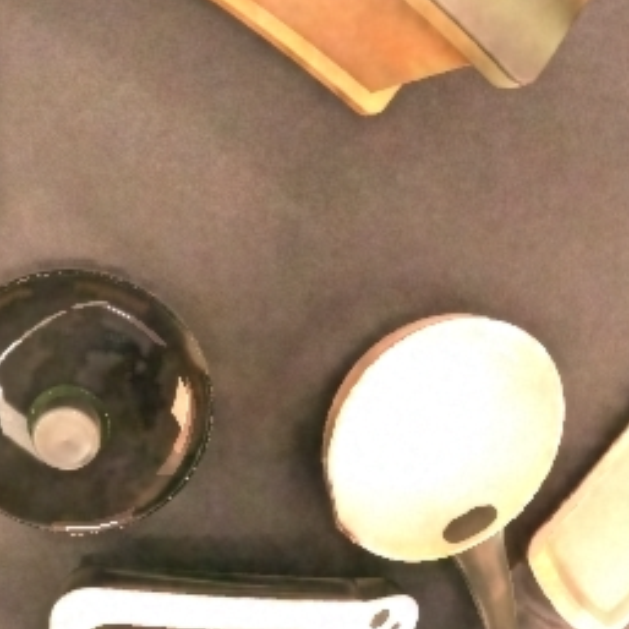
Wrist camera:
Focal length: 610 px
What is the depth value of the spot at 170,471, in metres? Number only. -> 0.231
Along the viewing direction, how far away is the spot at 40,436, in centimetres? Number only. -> 19.7
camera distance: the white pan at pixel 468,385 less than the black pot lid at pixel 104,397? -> No
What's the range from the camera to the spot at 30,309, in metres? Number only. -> 0.203
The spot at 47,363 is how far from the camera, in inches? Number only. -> 8.1
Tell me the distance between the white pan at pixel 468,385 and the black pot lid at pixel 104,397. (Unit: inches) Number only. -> 6.4
